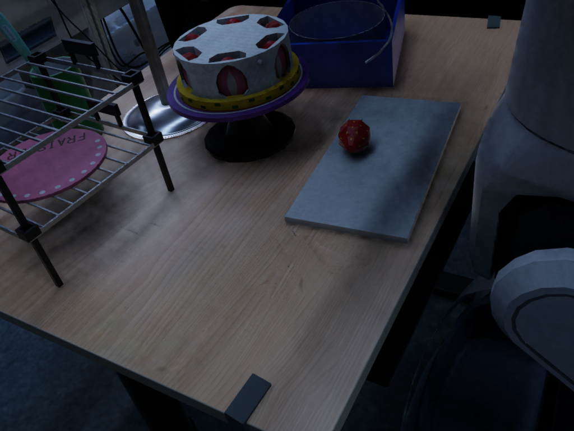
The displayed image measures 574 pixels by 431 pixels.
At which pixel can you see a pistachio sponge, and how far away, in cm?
[233,103], 65.4 cm

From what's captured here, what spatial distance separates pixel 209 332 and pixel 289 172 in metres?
0.248

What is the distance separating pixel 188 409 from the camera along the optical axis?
115.9 centimetres

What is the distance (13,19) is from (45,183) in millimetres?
1457

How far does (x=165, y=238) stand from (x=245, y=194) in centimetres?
10.8

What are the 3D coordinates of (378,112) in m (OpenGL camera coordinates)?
(0.122, 0.137, -0.757)

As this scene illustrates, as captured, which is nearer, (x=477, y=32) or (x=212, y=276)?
(x=212, y=276)

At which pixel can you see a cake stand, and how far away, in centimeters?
(276,133), 75.3 centimeters

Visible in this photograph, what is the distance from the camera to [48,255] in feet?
2.106

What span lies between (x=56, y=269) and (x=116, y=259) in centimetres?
6.8

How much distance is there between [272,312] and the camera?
1.738ft

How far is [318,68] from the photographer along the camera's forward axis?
828mm

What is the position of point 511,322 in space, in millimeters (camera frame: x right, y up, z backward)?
(200, -96, -506)

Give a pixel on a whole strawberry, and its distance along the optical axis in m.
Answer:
(356, 133), 0.668 m

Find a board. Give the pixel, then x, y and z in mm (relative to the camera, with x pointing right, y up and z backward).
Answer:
(390, 181), at (117, 38, -640)

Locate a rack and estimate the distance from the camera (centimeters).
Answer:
(28, 235), 54.4 centimeters

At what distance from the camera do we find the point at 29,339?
1.366 metres

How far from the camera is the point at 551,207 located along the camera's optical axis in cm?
48.1

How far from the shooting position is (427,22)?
97.6 centimetres

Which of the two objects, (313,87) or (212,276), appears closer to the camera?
(212,276)

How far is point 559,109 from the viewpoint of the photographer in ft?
1.400

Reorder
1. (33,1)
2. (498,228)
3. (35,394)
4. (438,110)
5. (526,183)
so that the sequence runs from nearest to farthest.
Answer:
1. (526,183)
2. (498,228)
3. (438,110)
4. (35,394)
5. (33,1)
